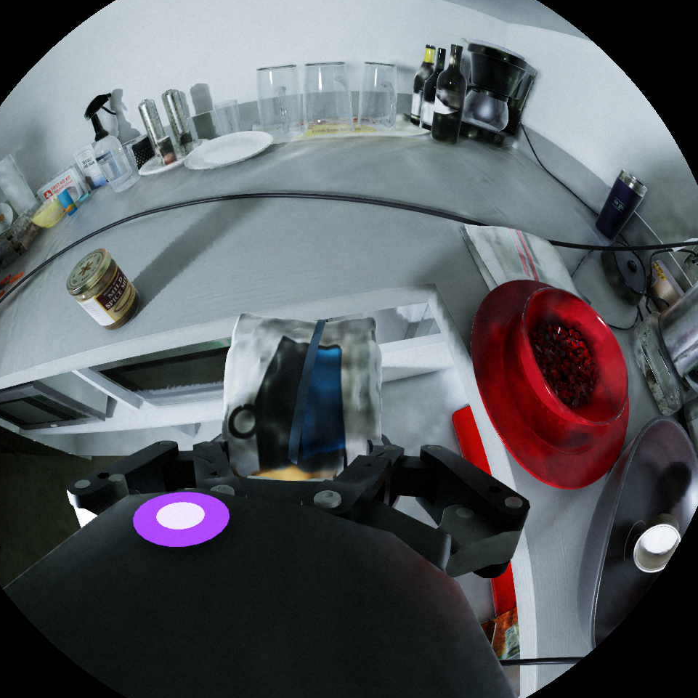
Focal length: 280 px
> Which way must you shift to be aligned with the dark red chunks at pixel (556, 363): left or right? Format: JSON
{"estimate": "right"}
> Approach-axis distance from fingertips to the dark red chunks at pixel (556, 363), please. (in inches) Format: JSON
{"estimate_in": 2.8}
